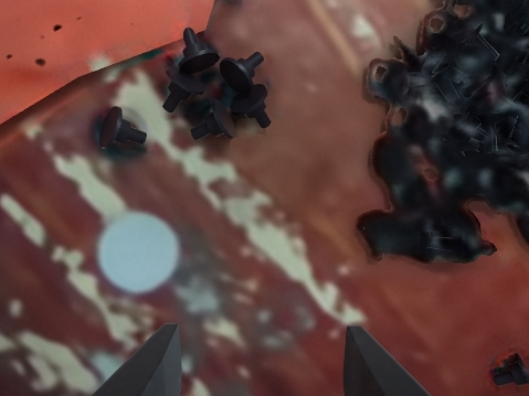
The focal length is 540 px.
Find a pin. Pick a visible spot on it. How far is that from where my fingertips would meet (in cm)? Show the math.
Where the fingertips would meet: pixel (262, 349), depth ≈ 11.0 cm
Pin: pixel (198, 60), depth ≈ 17.2 cm
Forward = object depth - fingertip depth = 17.2 - 11.0 = 6.2 cm
Right of the fingertips ≈ -2.0 cm
Down from the fingertips ≈ -6.8 cm
Total distance = √(forward² + right² + down²) = √(6.2² + (-2.0)² + (-6.8)²) = 9.4 cm
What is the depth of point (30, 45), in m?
0.158
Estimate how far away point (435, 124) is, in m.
0.199
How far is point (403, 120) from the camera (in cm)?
19.5
